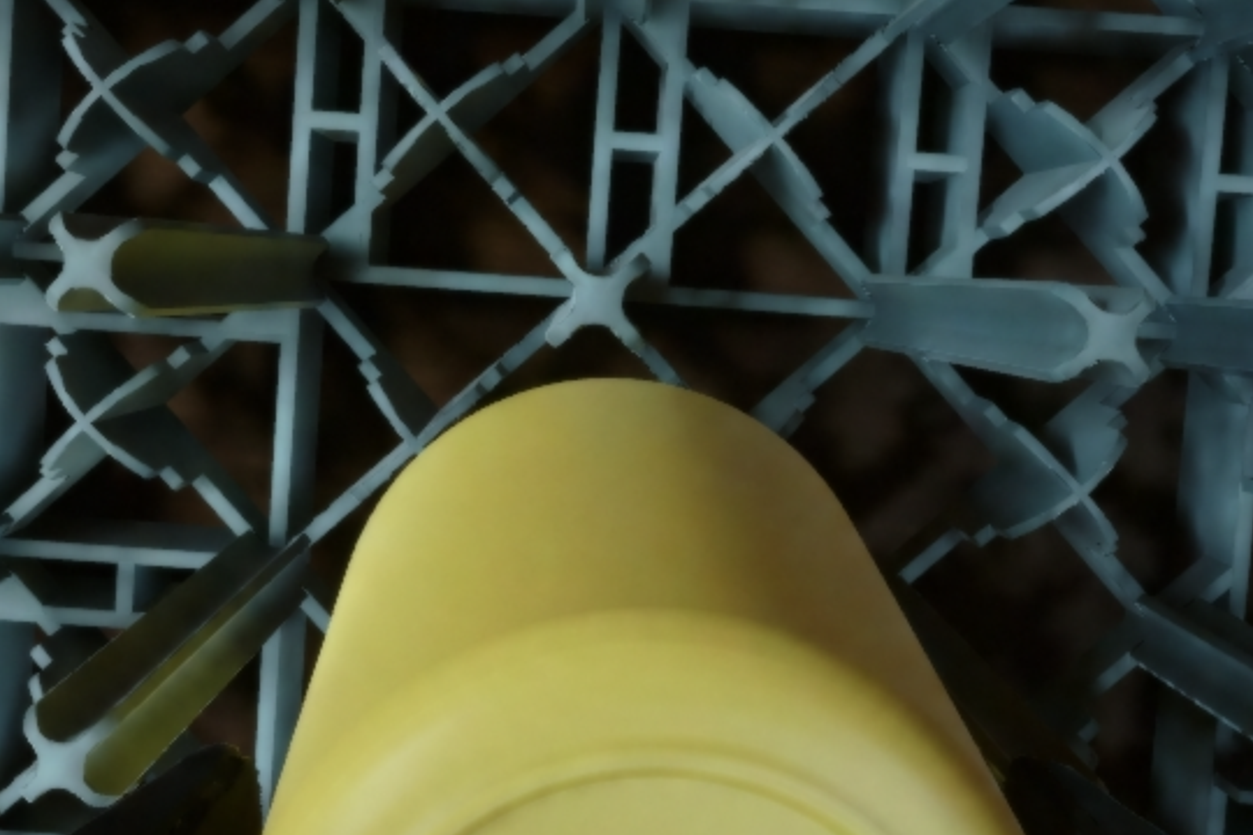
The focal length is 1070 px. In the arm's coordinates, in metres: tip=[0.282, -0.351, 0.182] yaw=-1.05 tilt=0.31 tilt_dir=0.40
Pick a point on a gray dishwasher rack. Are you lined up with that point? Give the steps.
Gray dishwasher rack: pixel (1247, 792)
Where the gripper would land: (603, 519)
Error right in the image ≈ 0.109 m
Error up in the image ≈ -0.042 m
Image right, in the arm's axes = (cos(yaw), sin(yaw)) = (cos(-1.05), sin(-1.05)) = (0.498, -0.867)
Image up, in the arm's axes = (-sin(yaw), cos(yaw)) = (0.867, 0.498)
Move = error right × image right + error up × image up = 0.109 × (0.498, -0.867) + (-0.042) × (0.867, 0.498) = (0.018, -0.115) m
Target = tip + move = (0.282, -0.351) + (0.018, -0.115) = (0.300, -0.466) m
Distance to move = √(0.018² + (-0.115)²) = 0.116 m
Lined up (within 0.02 m)? 0.116 ≥ 0.02, so no
